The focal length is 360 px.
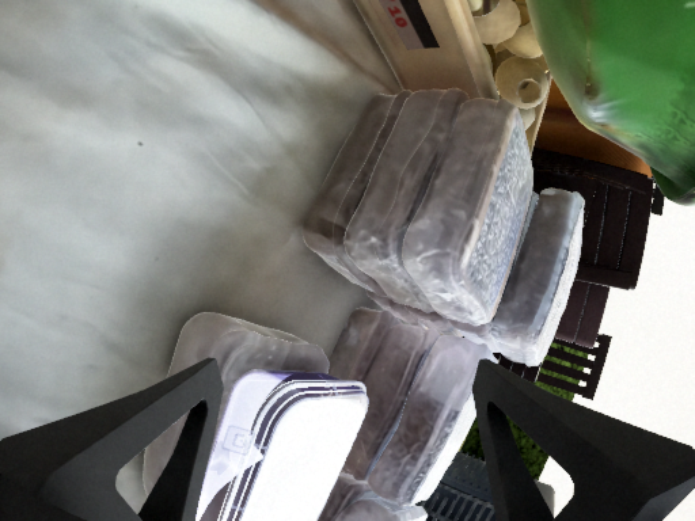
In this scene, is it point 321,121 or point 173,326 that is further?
point 321,121

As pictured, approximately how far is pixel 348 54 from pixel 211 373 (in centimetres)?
22.8

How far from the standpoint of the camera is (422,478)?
21.5 centimetres

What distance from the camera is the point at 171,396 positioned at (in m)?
0.078

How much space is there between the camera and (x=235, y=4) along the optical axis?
139mm

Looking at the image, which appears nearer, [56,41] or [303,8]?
[56,41]

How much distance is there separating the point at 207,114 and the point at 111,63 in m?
0.058

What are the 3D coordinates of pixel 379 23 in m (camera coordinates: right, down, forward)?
(0.024, -0.176, 0.224)

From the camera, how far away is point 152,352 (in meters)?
0.168

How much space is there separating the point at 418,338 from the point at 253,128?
19.5cm

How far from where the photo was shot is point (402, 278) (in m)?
0.213

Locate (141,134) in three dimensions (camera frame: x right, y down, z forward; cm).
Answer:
(-9.4, -5.8, 13.7)

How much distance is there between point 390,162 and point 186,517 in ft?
0.691

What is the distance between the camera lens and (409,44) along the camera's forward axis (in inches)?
9.03

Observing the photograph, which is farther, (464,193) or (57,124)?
(464,193)

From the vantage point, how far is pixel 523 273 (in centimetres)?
25.0

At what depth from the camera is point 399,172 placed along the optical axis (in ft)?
0.684
